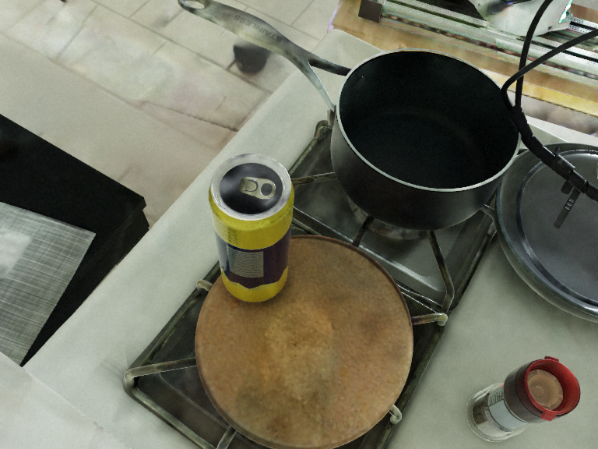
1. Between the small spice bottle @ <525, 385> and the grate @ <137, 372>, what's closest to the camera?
The small spice bottle.
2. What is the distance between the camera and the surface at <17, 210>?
73.5 centimetres.
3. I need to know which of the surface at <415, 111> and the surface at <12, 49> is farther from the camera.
The surface at <12, 49>.
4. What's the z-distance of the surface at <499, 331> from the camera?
51.8 centimetres.
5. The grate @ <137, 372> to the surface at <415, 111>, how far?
38.4 centimetres.
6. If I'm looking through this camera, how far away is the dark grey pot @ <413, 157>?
56.3 centimetres.
